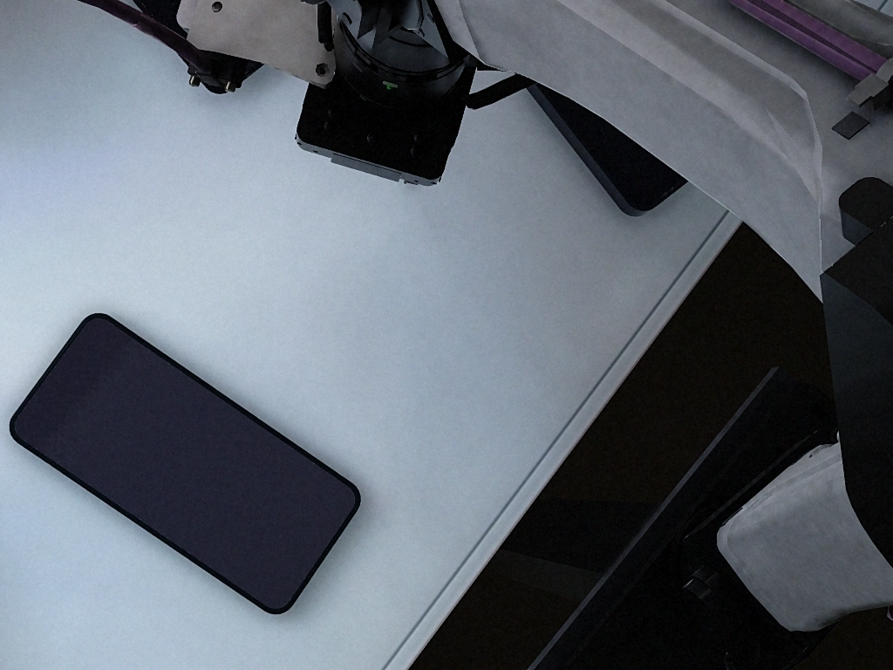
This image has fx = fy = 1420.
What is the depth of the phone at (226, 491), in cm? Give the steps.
True span ≈ 16.6 cm
Edges: (47, 368), (324, 558)
Span in pixels = √((324 − 47)² + (558 − 368)²) = 336 px
Depth = focal length × true span / span in pixels = 1420 × 16.6 / 336 = 70.2 cm
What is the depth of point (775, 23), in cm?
33.9
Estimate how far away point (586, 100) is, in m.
0.409
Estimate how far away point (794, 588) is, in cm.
53.6
